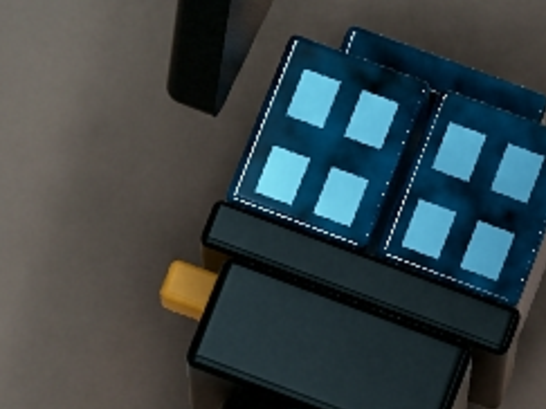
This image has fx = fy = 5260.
Prompt: what is distance of the switch @ [376, 264] to the camera
Response: 58.0 centimeters

Prompt: please estimate depth for the point at [5, 129]
Response: 61.3 centimeters

Prompt: what is distance of the point at [77, 61] to the camera
Response: 61.4 centimeters

Prompt: In this picture, how far from the camera is the point at [378, 365]?
Response: 57.6 centimeters

Prompt: Determine whether the point at [75, 210] is located at a distance greater than 30 centimeters from the camera.
Response: yes

